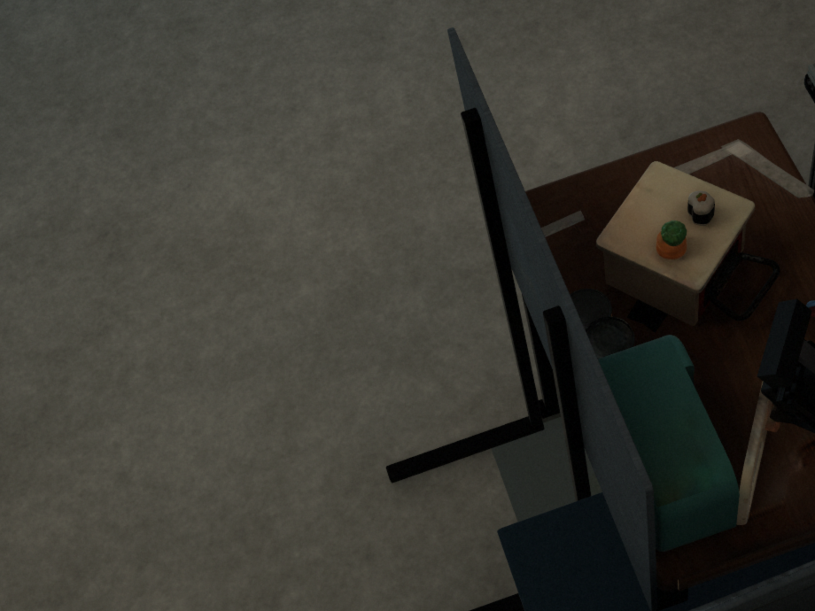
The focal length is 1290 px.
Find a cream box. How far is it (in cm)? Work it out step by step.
Pixel: (640, 259)
Endpoints: (635, 298), (709, 183)
Size in pixels = √((709 − 635)² + (298 − 183)²) = 137 px
True size ≈ 17.4 cm
Depth = focal length × true size ÷ size in pixels = 1290 × 17.4 ÷ 137 = 163.8 cm
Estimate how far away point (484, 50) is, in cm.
279.8
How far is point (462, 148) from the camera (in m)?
2.672
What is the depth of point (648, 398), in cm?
144.0
